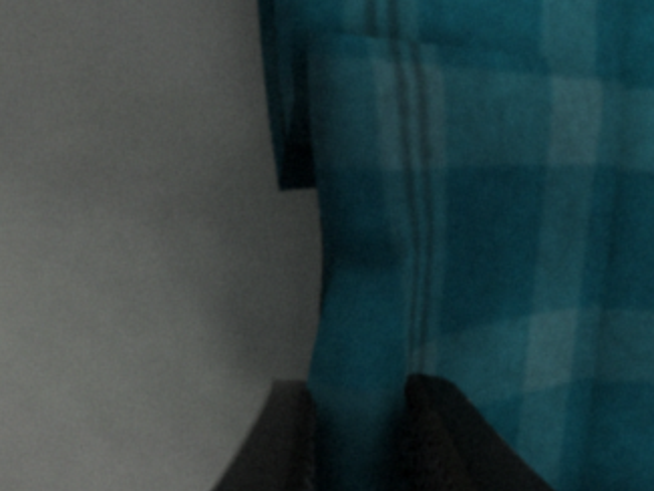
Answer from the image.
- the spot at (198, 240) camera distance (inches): 7.2
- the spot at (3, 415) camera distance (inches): 7.6
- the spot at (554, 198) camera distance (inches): 6.0
